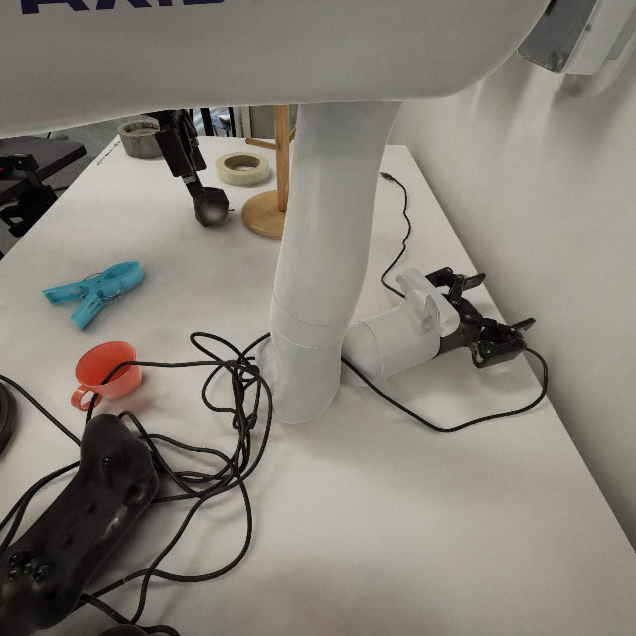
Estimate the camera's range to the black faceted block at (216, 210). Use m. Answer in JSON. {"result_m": 0.562}
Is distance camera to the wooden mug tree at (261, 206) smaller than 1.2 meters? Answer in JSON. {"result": true}
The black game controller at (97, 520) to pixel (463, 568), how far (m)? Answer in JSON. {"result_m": 0.303}
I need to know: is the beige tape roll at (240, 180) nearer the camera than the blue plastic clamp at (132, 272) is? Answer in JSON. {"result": false}
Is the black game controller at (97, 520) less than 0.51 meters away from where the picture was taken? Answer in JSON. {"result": true}
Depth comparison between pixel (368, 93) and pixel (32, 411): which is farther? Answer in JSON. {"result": "pixel (32, 411)"}
